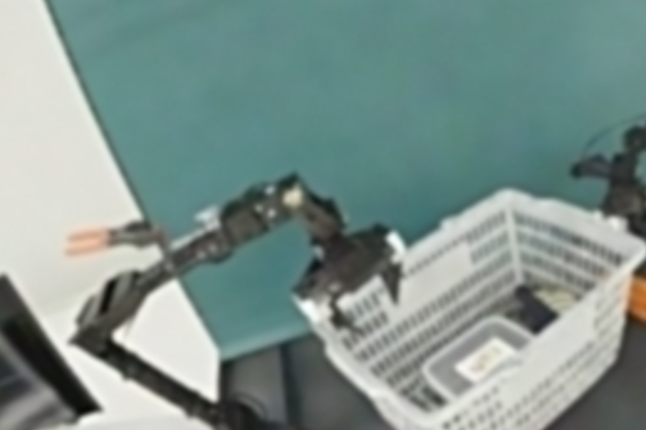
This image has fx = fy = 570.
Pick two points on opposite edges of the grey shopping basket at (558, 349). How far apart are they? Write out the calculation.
Actual size ≈ 46.3 cm
Edge pixels: (381, 410), (603, 222)
Size in pixels = √((603 − 381)² + (410 − 222)²) = 291 px
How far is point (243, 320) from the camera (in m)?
1.218
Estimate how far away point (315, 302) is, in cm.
72.1
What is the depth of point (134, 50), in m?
0.896
